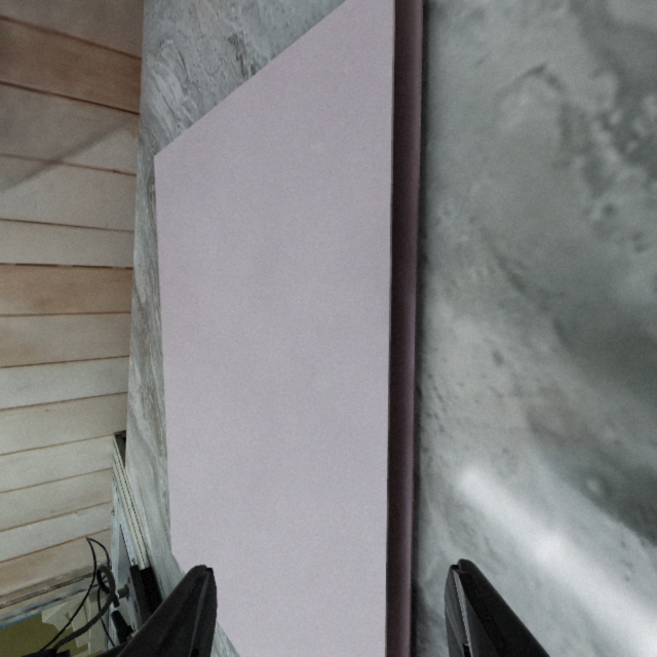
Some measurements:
the pink folder seen at (248,258) depth from viewpoint	19.9 cm.
3D distance between the pink folder seen at (248,258) and point (611,299)	14.8 cm.
point (197,296) camera depth	25.3 cm.
